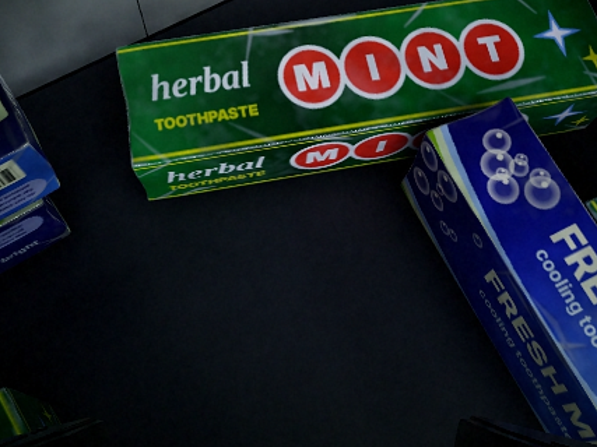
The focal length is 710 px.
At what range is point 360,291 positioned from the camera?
0.274 metres

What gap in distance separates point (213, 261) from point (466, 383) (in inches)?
4.16

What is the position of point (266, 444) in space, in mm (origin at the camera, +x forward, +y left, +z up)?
(253, 11, -79)

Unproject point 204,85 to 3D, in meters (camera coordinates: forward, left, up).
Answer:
(0.261, 0.035, 0.051)

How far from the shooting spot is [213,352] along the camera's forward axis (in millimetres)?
263

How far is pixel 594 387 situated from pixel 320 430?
94mm

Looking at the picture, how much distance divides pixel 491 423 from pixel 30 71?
27.4 centimetres

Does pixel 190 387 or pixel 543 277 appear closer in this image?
pixel 543 277

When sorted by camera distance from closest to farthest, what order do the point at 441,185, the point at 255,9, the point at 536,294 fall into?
1. the point at 536,294
2. the point at 441,185
3. the point at 255,9

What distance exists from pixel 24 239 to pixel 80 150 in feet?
0.161

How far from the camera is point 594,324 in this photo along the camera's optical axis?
22.4cm

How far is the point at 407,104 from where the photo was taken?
0.862 ft

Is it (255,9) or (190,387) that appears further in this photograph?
(255,9)

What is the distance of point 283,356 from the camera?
264mm

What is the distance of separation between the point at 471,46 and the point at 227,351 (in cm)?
14.8

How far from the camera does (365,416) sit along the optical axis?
0.258 m

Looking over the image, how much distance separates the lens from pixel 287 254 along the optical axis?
277 mm

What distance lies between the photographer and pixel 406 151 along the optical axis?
11.23 inches

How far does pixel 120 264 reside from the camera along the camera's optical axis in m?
0.273

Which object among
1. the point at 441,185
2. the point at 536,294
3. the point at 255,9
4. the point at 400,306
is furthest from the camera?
the point at 255,9

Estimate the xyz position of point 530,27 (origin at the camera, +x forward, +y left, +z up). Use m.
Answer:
(0.277, -0.090, 0.076)

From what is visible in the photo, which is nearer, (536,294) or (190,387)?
(536,294)

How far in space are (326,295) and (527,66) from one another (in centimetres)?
11.6
